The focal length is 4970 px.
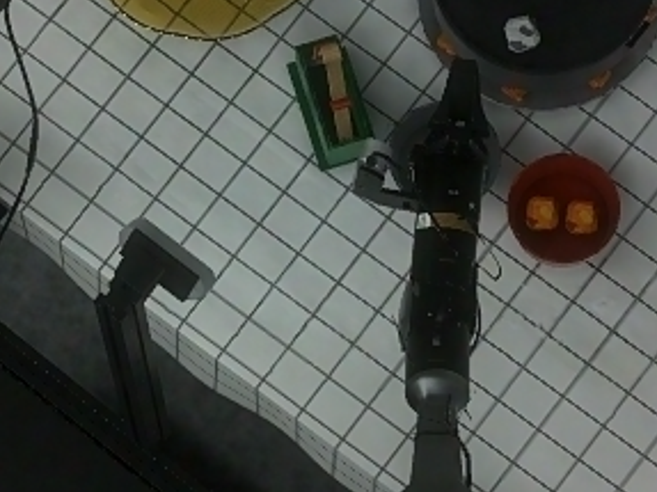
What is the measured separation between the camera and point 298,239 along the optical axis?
15.668ft

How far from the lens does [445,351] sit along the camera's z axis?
4.36 metres

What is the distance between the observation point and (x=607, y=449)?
4.72 meters

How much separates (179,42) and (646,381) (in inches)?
22.02

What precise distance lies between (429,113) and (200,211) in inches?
9.42

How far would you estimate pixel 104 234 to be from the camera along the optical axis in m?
4.78

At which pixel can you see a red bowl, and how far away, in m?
(539, 179), 4.779 m

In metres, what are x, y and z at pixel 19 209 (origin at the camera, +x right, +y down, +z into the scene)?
(-0.298, -0.035, 4.786)

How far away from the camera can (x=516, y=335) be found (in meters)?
4.75

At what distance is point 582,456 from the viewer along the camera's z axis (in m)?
4.72

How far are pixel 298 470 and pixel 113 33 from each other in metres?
0.82

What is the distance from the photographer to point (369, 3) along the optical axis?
15.843 feet

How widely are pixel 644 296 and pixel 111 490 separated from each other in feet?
1.78

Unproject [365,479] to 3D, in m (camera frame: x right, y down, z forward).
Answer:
(0.035, 0.223, 4.753)

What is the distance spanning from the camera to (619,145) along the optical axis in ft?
15.73
